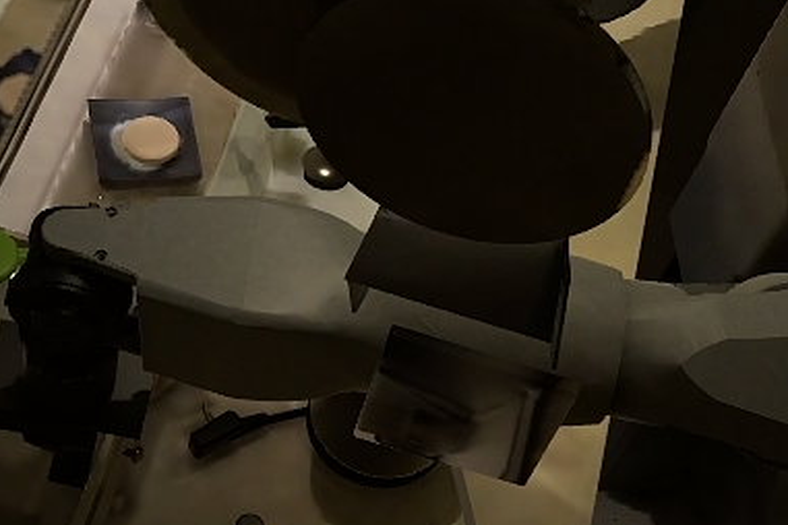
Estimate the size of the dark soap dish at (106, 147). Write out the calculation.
Physical size ≈ 8.8 cm
Edges: (93, 145), (196, 139)
Size in pixels = √((196 - 93)² + (145 - 139)²) = 103 px
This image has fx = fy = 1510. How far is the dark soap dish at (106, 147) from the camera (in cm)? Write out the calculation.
Distance from the camera = focal length × physical size / size in pixels = 1510 × 8.8 / 103 = 129.0 cm
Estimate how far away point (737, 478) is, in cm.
189.5
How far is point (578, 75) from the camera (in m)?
0.550
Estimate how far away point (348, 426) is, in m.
1.184
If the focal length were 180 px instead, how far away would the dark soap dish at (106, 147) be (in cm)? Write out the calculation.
Distance from the camera = focal length × physical size / size in pixels = 180 × 8.8 / 103 = 15.4 cm
